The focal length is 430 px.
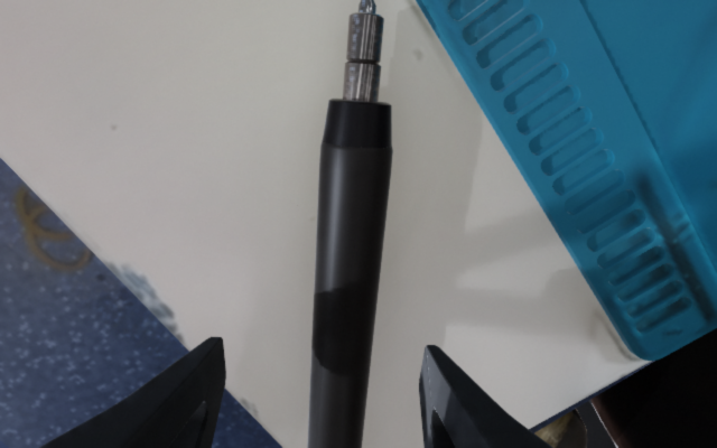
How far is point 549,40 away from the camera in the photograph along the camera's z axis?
0.103m

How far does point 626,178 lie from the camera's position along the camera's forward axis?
11.3cm

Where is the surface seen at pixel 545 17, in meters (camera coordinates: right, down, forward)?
(0.044, -0.049, 0.101)

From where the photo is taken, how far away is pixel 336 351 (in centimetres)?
11.2

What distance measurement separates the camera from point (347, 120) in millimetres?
95

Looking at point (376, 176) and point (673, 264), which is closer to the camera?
point (376, 176)

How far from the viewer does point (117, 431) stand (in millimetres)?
62

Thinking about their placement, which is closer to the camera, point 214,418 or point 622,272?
point 214,418

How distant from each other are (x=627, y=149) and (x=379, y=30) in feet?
0.235

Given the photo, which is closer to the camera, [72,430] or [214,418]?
[72,430]

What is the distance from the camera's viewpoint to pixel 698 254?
0.120 m

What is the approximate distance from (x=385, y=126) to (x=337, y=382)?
0.069 metres

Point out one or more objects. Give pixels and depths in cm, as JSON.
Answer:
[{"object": "black electric screwdriver", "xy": [356, 230], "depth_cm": 10.2}]

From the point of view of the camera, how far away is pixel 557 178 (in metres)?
0.115

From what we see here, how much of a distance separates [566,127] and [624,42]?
0.076ft

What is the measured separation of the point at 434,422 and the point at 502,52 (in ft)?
0.293

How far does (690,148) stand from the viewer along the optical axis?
112mm

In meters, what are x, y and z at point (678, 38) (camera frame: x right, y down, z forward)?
(0.078, -0.045, 0.104)
